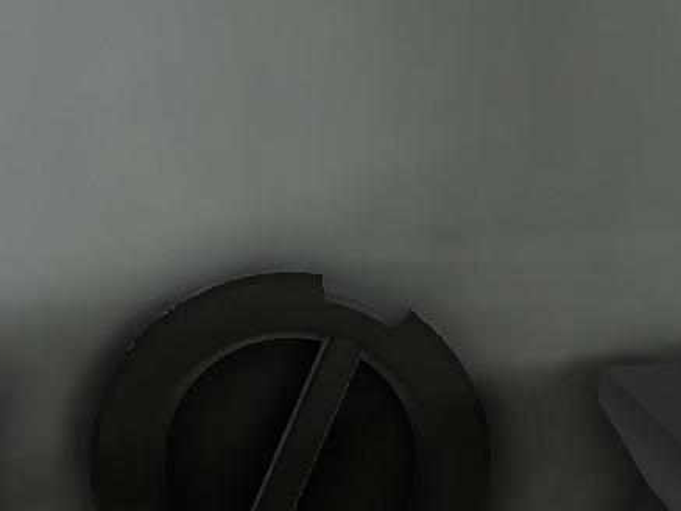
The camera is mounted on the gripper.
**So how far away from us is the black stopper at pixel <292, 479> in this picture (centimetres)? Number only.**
10.0

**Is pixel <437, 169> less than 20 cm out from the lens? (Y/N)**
Y

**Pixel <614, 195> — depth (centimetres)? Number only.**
10.3

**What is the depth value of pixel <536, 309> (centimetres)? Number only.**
10.4

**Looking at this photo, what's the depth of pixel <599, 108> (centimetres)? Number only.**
10.2

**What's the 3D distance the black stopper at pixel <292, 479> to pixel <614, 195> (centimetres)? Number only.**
3.7

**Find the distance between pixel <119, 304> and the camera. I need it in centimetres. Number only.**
10.3

